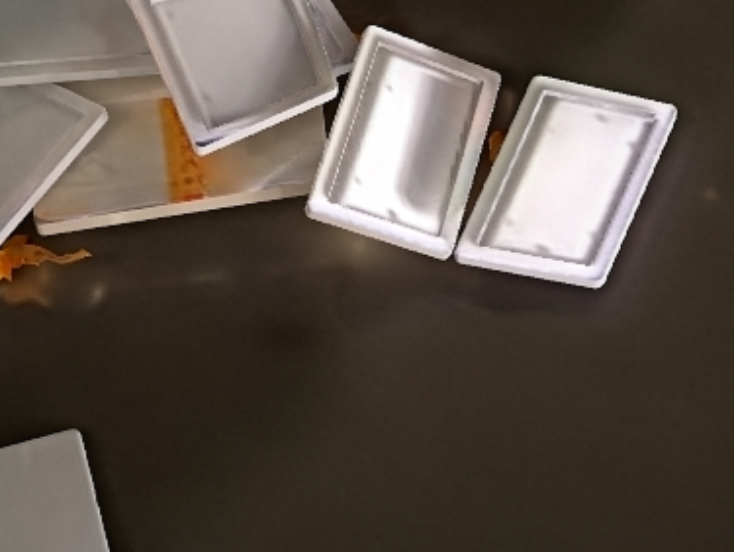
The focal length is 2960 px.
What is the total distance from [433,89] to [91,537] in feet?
2.840

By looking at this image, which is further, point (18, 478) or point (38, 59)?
point (38, 59)

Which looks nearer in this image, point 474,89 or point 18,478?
point 18,478

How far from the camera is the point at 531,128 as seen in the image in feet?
14.271

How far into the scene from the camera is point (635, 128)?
170.93 inches

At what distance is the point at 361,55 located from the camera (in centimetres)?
432.6

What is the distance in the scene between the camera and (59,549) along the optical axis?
3968 mm

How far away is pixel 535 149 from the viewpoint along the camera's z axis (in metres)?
4.326

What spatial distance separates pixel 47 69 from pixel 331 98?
1.407ft

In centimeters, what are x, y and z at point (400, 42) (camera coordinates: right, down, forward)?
(4.9, -34.5, 436.4)

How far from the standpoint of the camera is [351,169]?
4233 mm

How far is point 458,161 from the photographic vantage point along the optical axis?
430.7 cm

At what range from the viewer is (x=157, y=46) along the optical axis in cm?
429.3

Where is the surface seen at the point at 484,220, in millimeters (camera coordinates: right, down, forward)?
(168, -80, 4246)

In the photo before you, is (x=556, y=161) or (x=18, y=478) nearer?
(x=18, y=478)

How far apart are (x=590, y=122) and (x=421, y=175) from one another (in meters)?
0.274

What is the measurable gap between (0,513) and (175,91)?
26.12 inches
